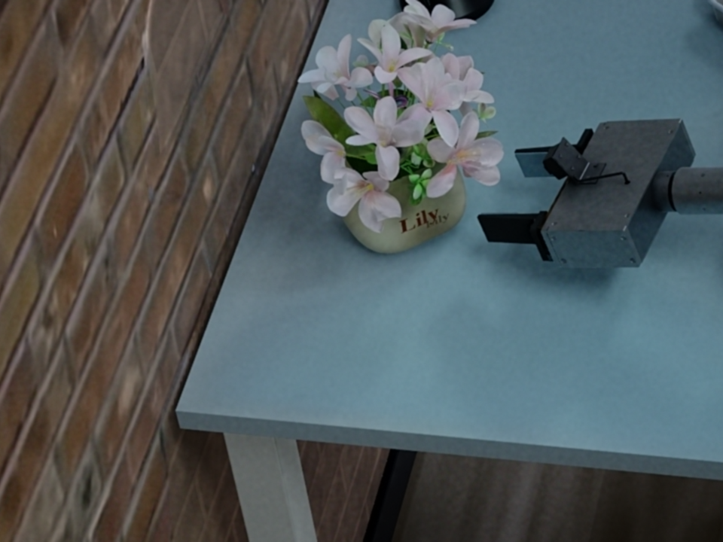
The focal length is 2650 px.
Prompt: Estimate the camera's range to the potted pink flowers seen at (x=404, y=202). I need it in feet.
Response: approximately 7.9 ft

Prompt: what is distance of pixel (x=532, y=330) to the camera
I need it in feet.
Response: approximately 7.7 ft

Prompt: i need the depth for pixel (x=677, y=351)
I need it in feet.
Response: approximately 7.6 ft

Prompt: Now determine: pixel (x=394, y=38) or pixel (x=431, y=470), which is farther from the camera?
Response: pixel (x=431, y=470)

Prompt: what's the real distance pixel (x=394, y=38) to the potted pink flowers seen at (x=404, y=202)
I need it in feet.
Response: approximately 0.5 ft

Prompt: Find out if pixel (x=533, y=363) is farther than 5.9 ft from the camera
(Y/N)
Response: Y

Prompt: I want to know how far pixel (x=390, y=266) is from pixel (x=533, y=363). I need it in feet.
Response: approximately 0.6 ft

